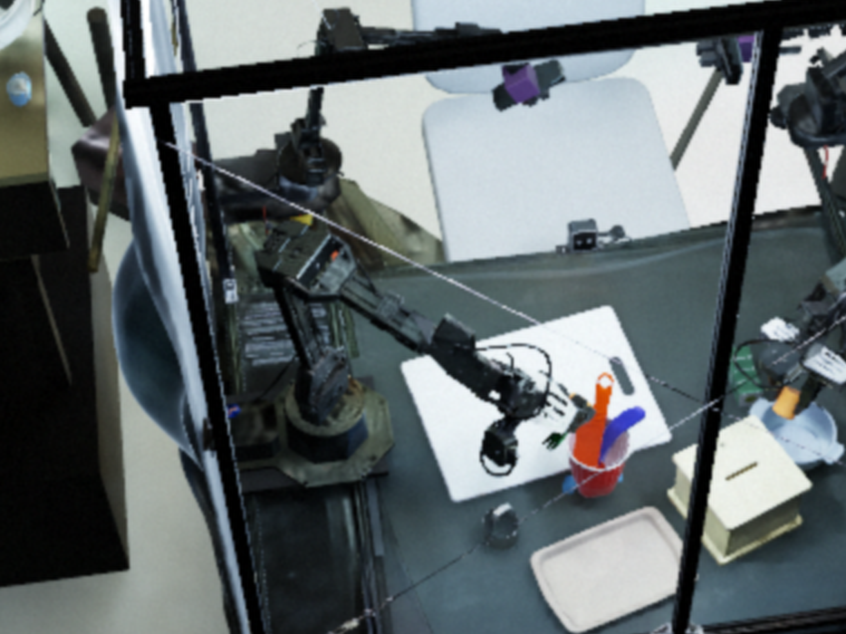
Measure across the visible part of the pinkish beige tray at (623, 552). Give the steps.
Real size ≈ 14.3 cm
Opposite edges: (595, 527), (630, 611)
Apparent size = √((630 − 595)² + (611 − 527)²) = 91 px
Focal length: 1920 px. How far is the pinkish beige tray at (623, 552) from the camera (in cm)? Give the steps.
Distance from the camera = focal length × real size ÷ apparent size = 1920 × 14.3 ÷ 91 = 301.7 cm
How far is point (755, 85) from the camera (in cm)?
185.3
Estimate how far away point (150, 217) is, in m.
1.946
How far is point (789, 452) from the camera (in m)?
3.003
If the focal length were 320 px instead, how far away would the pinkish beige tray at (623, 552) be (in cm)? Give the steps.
Distance from the camera = focal length × real size ÷ apparent size = 320 × 14.3 ÷ 91 = 50.3 cm
